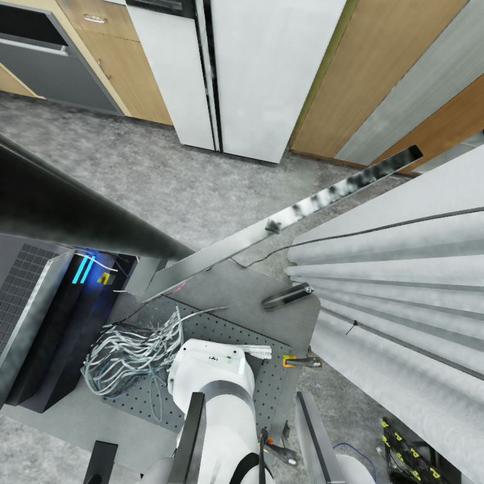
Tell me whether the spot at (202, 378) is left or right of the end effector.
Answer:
left
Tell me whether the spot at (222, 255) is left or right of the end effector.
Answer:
left
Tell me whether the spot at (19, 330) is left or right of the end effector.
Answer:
left
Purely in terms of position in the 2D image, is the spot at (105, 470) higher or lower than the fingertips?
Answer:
lower
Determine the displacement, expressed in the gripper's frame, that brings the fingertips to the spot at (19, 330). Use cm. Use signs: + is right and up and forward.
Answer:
-28.9, -4.2, 12.8
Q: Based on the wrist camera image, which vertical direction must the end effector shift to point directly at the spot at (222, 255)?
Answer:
up
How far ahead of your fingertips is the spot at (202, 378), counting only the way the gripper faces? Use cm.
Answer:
27.1
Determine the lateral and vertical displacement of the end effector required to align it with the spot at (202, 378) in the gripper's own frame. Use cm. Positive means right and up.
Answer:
-9.1, -25.1
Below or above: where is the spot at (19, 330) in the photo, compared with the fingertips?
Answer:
above
